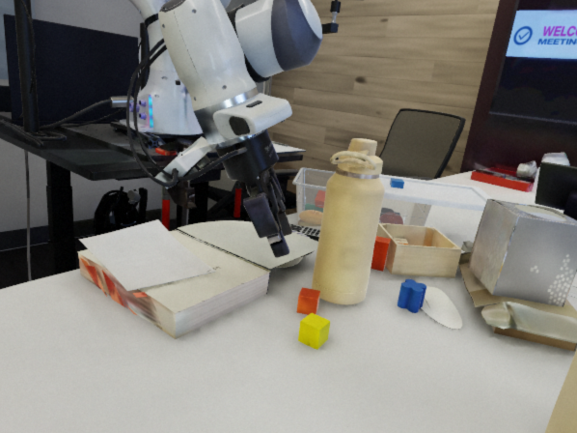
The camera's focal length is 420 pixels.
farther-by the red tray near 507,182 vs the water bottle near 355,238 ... 118 cm
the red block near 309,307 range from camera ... 63 cm
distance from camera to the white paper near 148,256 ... 67 cm
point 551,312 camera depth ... 62 cm
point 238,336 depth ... 57 cm
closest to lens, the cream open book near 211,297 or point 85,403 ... point 85,403
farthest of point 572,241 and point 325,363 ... point 572,241
